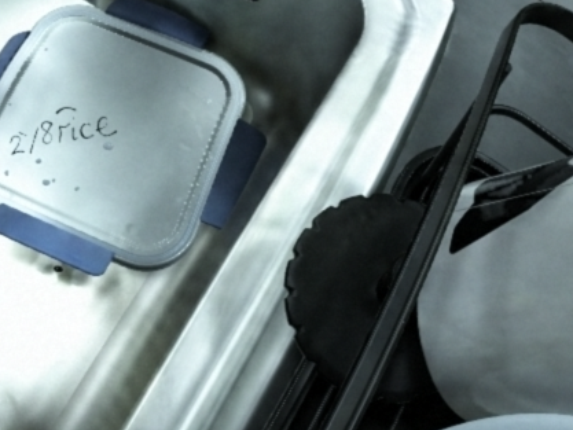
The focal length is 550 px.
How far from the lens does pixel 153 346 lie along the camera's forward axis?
1.032ft

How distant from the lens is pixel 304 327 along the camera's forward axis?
171 millimetres

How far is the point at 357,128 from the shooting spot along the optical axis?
259 mm

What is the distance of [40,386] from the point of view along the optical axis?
0.299 meters

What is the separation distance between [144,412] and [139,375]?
11.7 cm

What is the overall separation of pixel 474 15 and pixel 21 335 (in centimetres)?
34.7

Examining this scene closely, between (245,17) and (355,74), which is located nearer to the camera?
(355,74)

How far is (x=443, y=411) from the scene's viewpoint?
208 millimetres

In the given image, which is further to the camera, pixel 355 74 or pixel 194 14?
pixel 194 14

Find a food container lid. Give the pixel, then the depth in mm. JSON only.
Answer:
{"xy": [90, 158], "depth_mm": 339}

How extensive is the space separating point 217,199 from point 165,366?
0.550ft

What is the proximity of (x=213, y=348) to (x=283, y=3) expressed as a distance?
240mm

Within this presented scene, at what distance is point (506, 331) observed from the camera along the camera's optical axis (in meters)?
0.128

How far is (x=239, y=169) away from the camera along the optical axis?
368 millimetres

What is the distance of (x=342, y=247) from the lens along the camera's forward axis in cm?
18.3

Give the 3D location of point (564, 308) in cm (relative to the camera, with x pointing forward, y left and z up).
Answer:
(11.4, -6.4, -2.3)

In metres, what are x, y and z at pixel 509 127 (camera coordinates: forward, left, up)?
(0.290, -0.127, 0.048)
